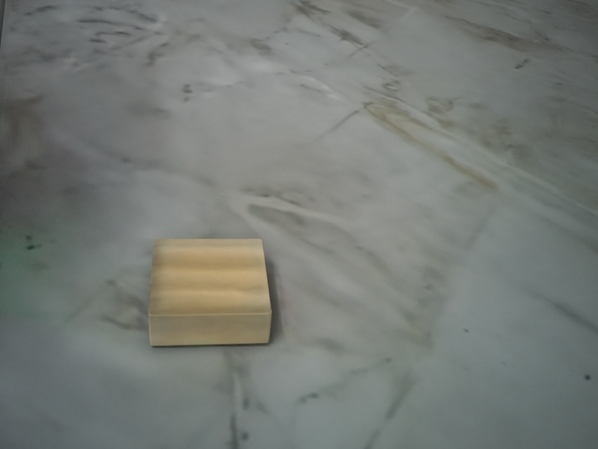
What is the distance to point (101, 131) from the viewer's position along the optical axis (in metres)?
0.28

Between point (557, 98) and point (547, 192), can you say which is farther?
point (557, 98)

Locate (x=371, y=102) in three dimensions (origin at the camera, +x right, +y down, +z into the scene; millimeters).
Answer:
(32, -54, 319)

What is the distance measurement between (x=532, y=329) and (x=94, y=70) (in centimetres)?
21.8

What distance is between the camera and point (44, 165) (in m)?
0.26

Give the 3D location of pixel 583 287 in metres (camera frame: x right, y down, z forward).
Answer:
(0.089, 0.020, 0.227)

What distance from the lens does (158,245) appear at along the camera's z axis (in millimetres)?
206

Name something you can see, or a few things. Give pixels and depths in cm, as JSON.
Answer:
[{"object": "small tan wooden block", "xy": [181, 313], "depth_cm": 18.5}]

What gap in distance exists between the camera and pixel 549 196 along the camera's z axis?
0.880 ft

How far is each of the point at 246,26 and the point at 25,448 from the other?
26.8 cm

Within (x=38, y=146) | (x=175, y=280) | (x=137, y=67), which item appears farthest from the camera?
(x=137, y=67)

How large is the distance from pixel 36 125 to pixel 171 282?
0.12 m

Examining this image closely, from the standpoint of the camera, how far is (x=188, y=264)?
7.88 inches

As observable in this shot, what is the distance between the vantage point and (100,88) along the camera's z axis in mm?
308

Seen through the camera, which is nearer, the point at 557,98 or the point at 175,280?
the point at 175,280

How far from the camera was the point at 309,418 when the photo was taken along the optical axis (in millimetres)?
177

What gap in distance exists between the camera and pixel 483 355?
19.9 cm

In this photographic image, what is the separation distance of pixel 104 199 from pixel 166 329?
0.07m
